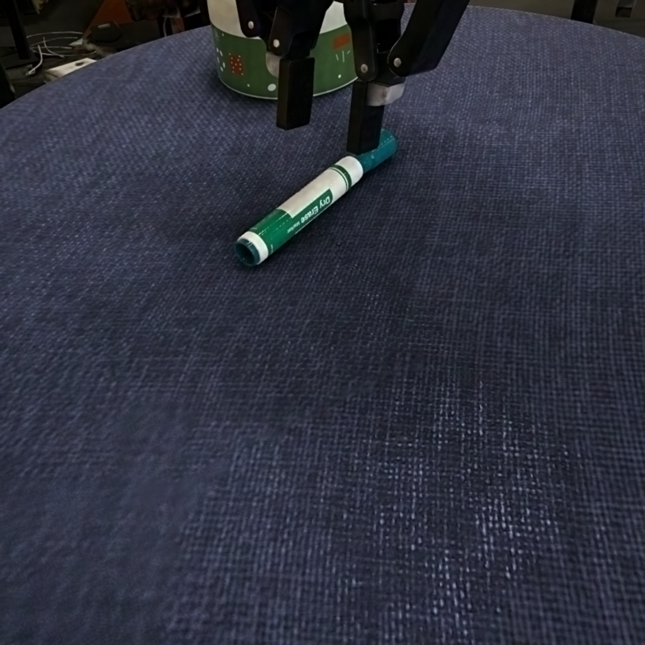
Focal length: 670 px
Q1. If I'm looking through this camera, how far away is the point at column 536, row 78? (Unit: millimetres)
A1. 490 mm

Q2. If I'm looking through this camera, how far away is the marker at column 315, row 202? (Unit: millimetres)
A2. 378 mm

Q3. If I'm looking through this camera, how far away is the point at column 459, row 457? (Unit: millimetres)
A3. 271 mm

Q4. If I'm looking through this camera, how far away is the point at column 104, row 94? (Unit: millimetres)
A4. 516 mm

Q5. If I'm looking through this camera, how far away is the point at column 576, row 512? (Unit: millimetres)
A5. 252 mm

